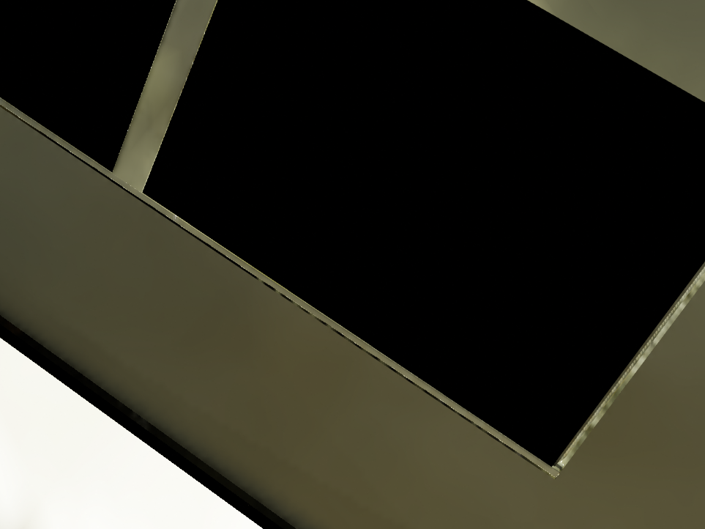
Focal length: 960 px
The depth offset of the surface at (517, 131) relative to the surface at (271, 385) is -0.61 metres.
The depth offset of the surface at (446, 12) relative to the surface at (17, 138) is -0.74 metres.
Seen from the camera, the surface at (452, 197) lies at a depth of 2.97 metres.
